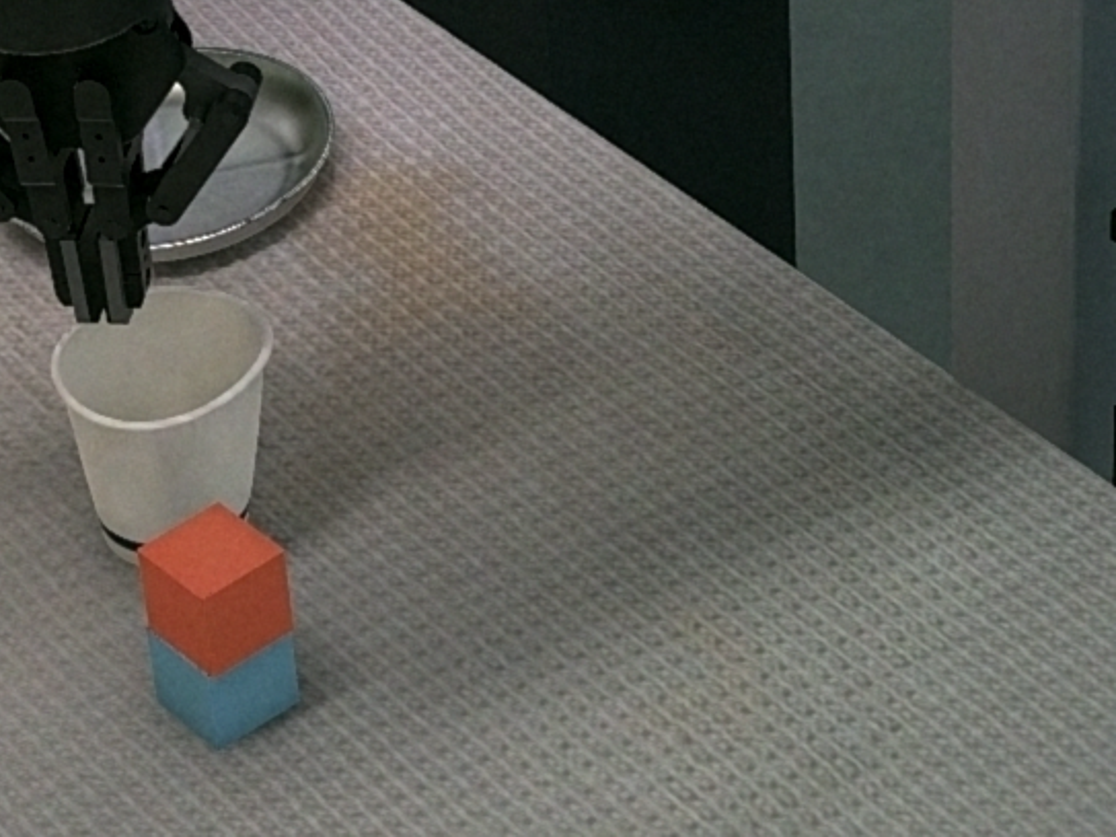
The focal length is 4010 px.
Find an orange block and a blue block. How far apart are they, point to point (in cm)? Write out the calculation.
Orange block: pixel (231, 605), depth ≈ 130.4 cm
Blue block: pixel (237, 700), depth ≈ 133.0 cm
Offset in the image plane ≈ 3.4 cm
Depth offset = 133.0 - 130.4 = 2.6 cm
Straight-line distance = √(offset in the image plane² + depth offset²) = √(3.4² + 2.6²) = 4.3 cm
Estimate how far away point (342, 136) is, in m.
1.622
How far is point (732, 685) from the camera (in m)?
1.339
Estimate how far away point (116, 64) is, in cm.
130.1
